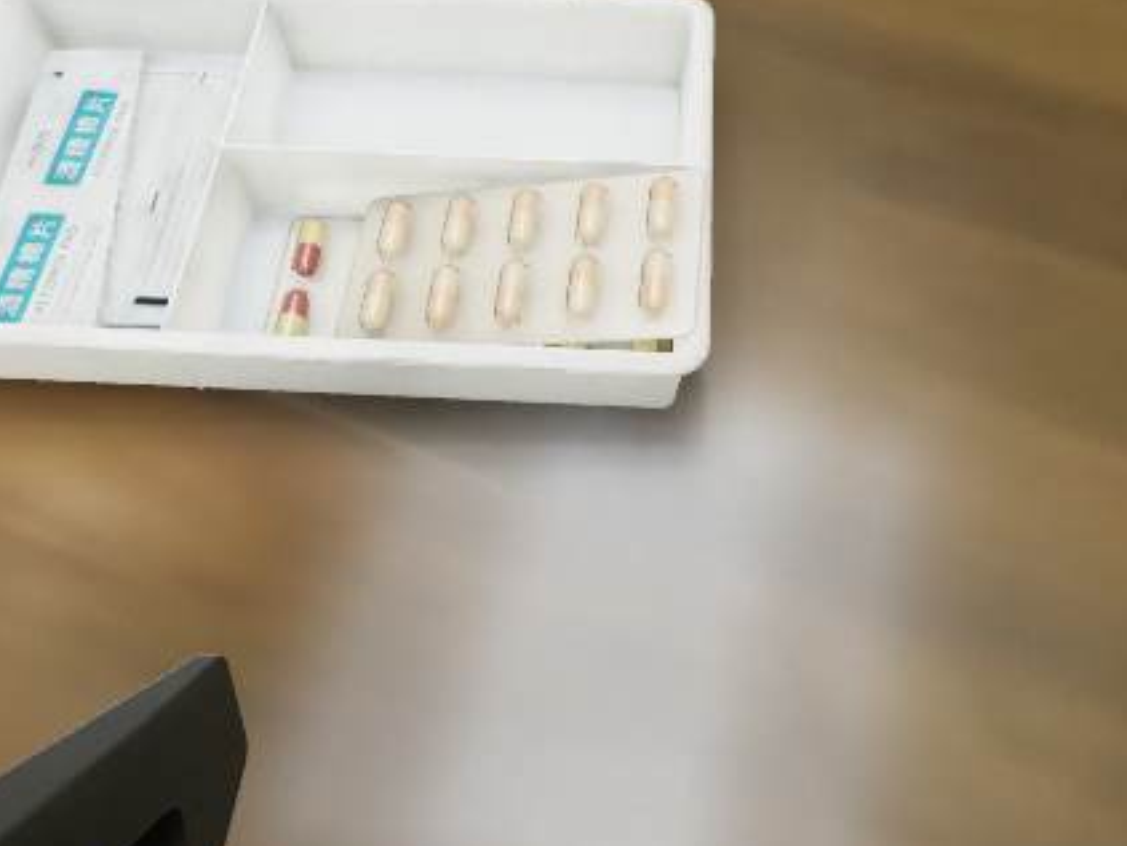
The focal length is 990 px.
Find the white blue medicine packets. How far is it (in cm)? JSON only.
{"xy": [54, 246], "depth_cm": 30.5}
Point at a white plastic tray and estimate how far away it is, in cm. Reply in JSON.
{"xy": [575, 68], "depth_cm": 34.8}
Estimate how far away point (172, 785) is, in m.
0.090
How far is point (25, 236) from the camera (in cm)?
30.7
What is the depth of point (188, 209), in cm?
31.7
